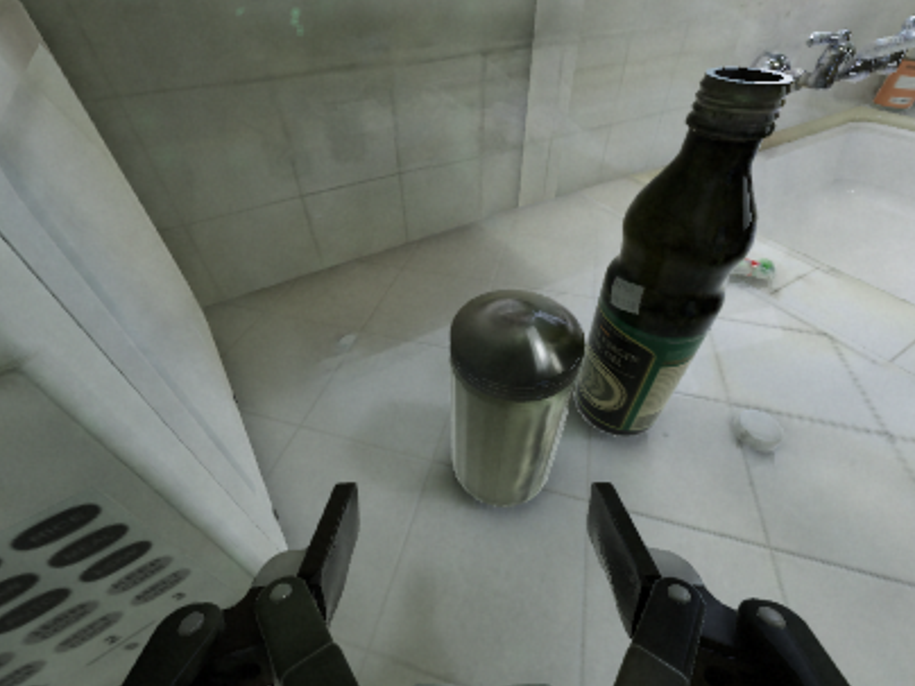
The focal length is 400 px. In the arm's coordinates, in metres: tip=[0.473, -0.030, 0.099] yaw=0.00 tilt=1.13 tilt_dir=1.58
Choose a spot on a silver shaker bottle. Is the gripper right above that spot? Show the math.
Silver shaker bottle: pixel (510, 469)
Spot straight below the gripper: (471, 577)
Error right in the image ≈ 0.023 m
Error up in the image ≈ 0.038 m
Image right, in the arm's axes = (cos(yaw), sin(yaw)) = (cos(0.00), sin(0.00)) = (1.000, 0.000)
Image up, in the arm's axes = (-sin(yaw), cos(yaw)) = (0.000, 1.000)
Move = error right · image right + error up · image up = 0.023 · (1.000, 0.000) + 0.038 · (0.000, 1.000) = (0.023, 0.038) m
Target = tip + move = (0.473, -0.030) + (0.023, 0.038) = (0.496, 0.008) m
Length of the move = √(0.023² + 0.038²) = 0.044 m
Lined up (within 0.02 m)? 0.044 ≥ 0.02, so no
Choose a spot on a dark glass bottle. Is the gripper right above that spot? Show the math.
Dark glass bottle: pixel (635, 315)
Spot straight below the gripper: (471, 577)
Error right in the image ≈ 0.094 m
Error up in the image ≈ 0.095 m
Image right, in the arm's axes = (cos(yaw), sin(yaw)) = (cos(0.00), sin(0.00)) = (1.000, 0.000)
Image up, in the arm's axes = (-sin(yaw), cos(yaw)) = (0.000, 1.000)
Move = error right · image right + error up · image up = 0.094 · (1.000, 0.000) + 0.095 · (0.000, 1.000) = (0.094, 0.095) m
Target = tip + move = (0.473, -0.030) + (0.094, 0.095) = (0.567, 0.065) m
Length of the move = √(0.094² + 0.095²) = 0.134 m
Lined up (within 0.02 m)? 0.134 ≥ 0.02, so no
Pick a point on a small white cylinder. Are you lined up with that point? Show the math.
Small white cylinder: pixel (768, 431)
Spot straight below the gripper: (471, 577)
Error right in the image ≈ 0.219 m
Error up in the image ≈ 0.088 m
Image right, in the arm's axes = (cos(yaw), sin(yaw)) = (cos(0.00), sin(0.00)) = (1.000, 0.000)
Image up, in the arm's axes = (-sin(yaw), cos(yaw)) = (0.000, 1.000)
Move = error right · image right + error up · image up = 0.219 · (1.000, 0.000) + 0.088 · (0.000, 1.000) = (0.219, 0.088) m
Target = tip + move = (0.473, -0.030) + (0.219, 0.088) = (0.692, 0.058) m
Length of the move = √(0.219² + 0.088²) = 0.236 m
Lined up (within 0.02 m)? 0.236 ≥ 0.02, so no
